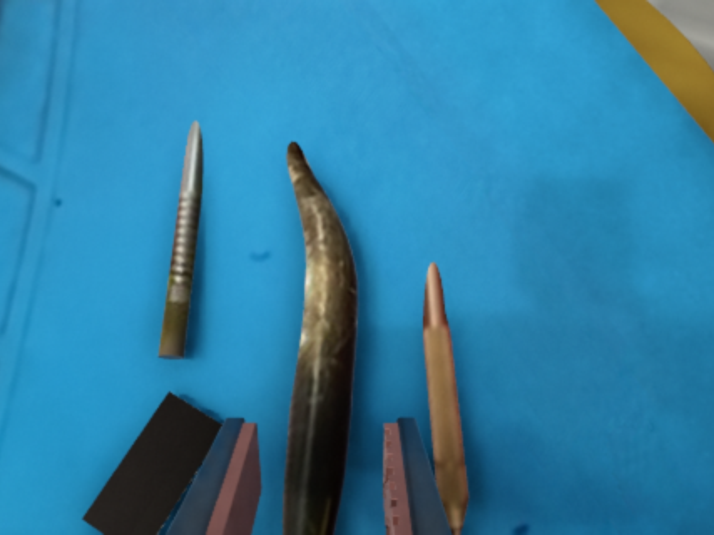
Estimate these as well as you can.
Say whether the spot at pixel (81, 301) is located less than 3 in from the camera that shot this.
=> No
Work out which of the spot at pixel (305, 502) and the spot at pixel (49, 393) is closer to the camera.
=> The spot at pixel (305, 502)
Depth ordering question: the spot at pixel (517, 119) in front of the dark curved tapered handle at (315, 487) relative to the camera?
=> No
